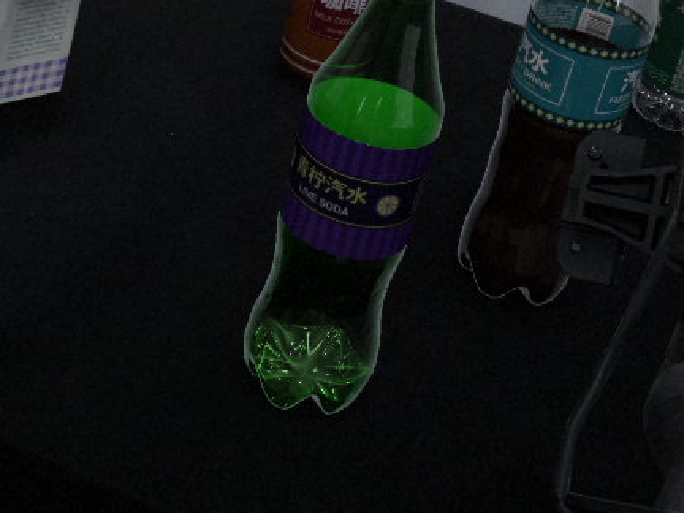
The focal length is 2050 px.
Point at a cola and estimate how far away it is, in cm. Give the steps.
Position in the image: (569, 83)
Edge pixels: (513, 66), (630, 105)
Span in pixels = √((630 − 513)² + (105 − 66)²) = 123 px
Actual span ≈ 6.1 cm
Depth = focal length × actual span / span in pixels = 2050 × 6.1 / 123 = 101.7 cm
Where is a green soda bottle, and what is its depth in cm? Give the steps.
Position in the image: (304, 345)
Edge pixels: (293, 153), (422, 187)
Span in pixels = √((422 − 293)² + (187 − 153)²) = 133 px
Actual span ≈ 6.0 cm
Depth = focal length × actual span / span in pixels = 2050 × 6.0 / 133 = 92.5 cm
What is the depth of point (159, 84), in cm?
124.6
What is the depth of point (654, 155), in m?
1.270
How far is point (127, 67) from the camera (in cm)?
125.8
